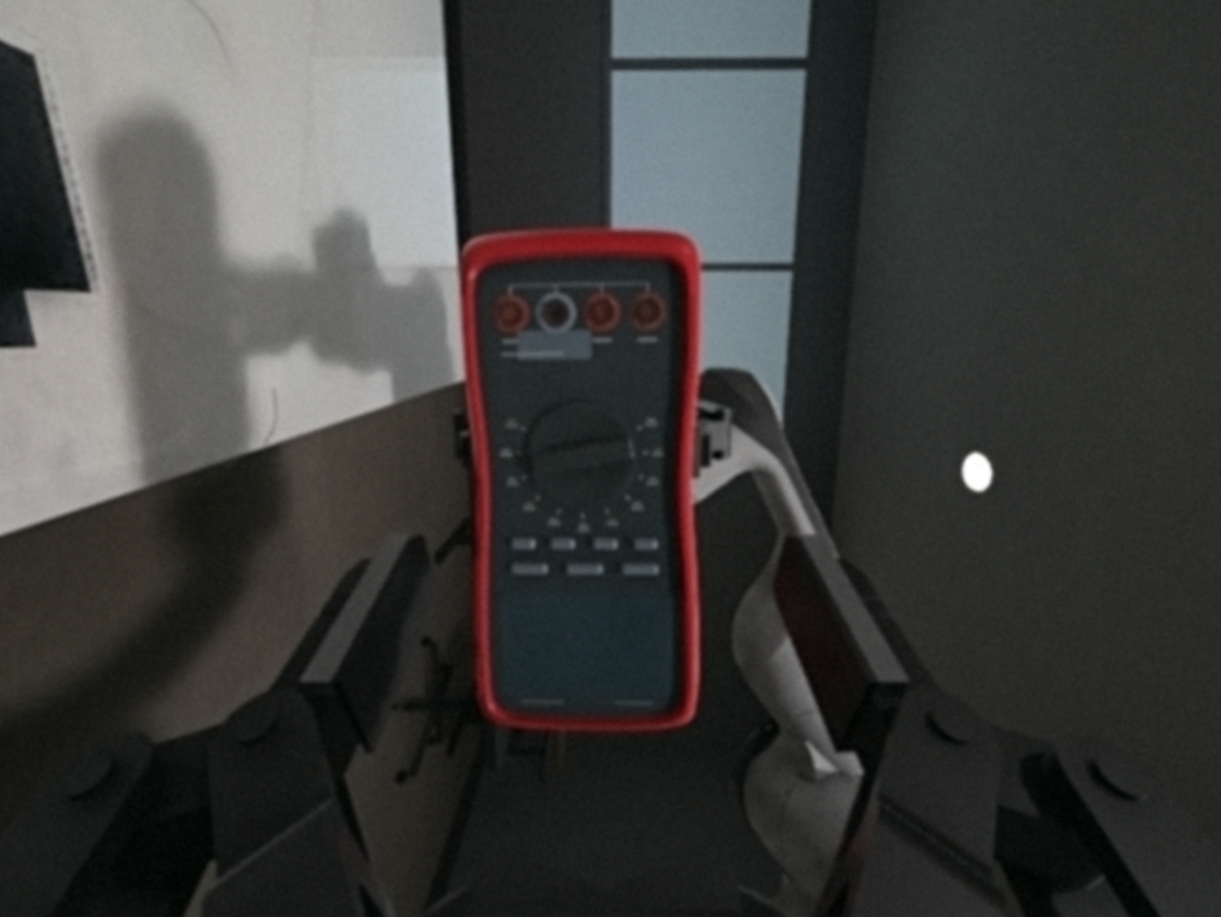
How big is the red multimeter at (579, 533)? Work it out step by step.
Real span ≈ 19.0 cm
Edges: (579, 229), (579, 729)
Apparent span = 729 - 229 = 500 px
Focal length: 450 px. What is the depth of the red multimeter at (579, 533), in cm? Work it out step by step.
Distance from the camera = focal length × real span / apparent span = 450 × 19.0 / 500 = 17.1 cm
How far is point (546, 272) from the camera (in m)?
0.158
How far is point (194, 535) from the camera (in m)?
1.120
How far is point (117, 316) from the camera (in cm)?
24.5
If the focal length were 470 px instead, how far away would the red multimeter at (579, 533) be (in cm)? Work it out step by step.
Distance from the camera = focal length × real span / apparent span = 470 × 19.0 / 500 = 17.9 cm
